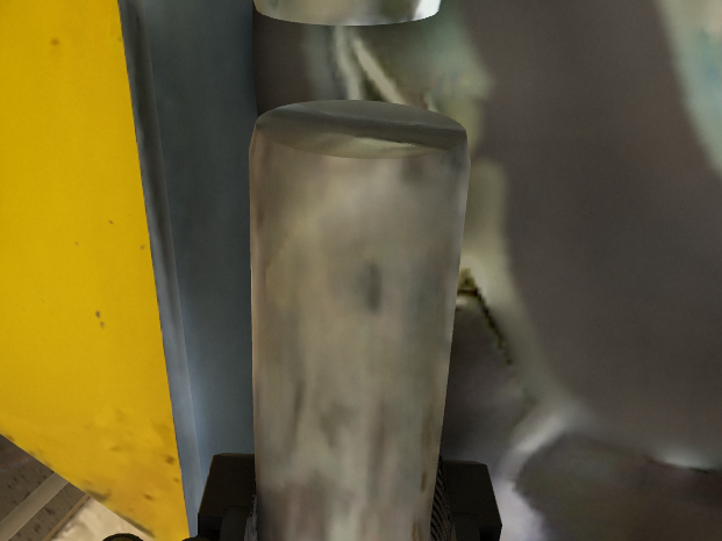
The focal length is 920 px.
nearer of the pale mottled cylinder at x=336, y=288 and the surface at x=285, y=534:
The pale mottled cylinder at x=336, y=288
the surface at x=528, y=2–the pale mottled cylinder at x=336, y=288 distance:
61 millimeters
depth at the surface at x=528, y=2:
153 millimeters
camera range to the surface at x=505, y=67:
163 millimeters
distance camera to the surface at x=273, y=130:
133 millimeters
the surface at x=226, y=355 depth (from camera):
194 millimeters
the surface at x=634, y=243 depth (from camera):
170 millimeters
